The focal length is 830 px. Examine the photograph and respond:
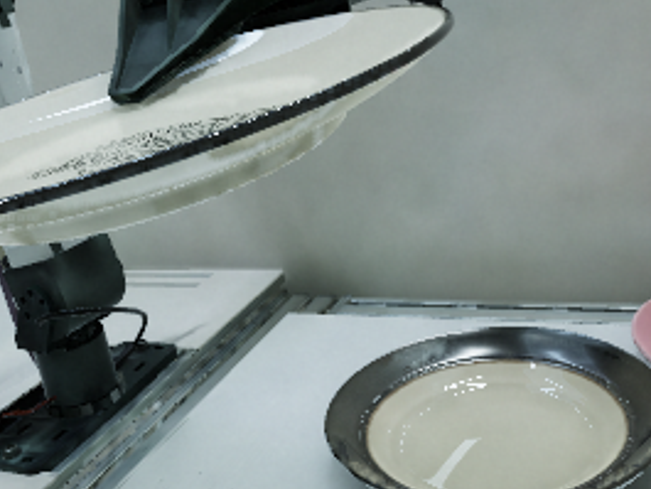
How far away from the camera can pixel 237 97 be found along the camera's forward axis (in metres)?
0.306

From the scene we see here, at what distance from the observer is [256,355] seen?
78.5 centimetres

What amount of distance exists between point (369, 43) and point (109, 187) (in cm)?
15.1

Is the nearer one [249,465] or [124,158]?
[124,158]

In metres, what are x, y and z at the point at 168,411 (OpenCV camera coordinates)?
(-0.141, 0.147, 0.736)

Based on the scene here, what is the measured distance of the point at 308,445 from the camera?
628mm

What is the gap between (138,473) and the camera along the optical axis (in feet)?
2.068

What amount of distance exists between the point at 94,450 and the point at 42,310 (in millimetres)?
122

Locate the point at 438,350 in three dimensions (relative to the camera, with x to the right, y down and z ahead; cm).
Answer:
(8.8, 8.3, 67.8)

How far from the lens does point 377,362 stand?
663mm

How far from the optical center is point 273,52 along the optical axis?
0.344 metres

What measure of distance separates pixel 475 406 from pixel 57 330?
1.080 feet

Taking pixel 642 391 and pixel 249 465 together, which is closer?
pixel 642 391

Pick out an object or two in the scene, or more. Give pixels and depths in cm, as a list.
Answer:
- cream plate [89,163]: 26.4 cm

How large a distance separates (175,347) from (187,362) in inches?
0.74

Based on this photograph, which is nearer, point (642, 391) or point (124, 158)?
point (124, 158)

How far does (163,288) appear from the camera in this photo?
96.5cm

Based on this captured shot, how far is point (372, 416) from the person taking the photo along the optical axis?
61.7 centimetres
